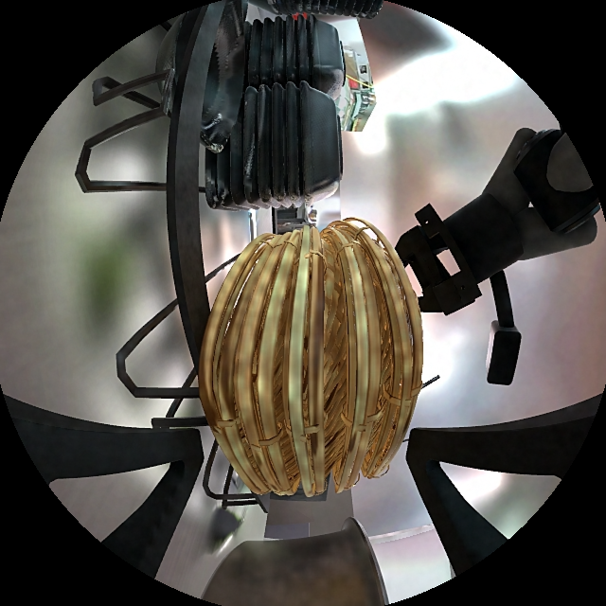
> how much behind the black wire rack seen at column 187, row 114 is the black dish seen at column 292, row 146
6.7 centimeters
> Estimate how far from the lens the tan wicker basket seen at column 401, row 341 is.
5.3 centimeters
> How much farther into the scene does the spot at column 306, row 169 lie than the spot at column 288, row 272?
3.7 centimeters
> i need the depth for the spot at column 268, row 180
11.5 centimeters
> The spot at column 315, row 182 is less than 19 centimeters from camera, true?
Yep
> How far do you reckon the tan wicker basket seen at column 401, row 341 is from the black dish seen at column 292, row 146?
12.0 centimeters
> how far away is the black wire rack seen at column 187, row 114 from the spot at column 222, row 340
7.0 centimeters
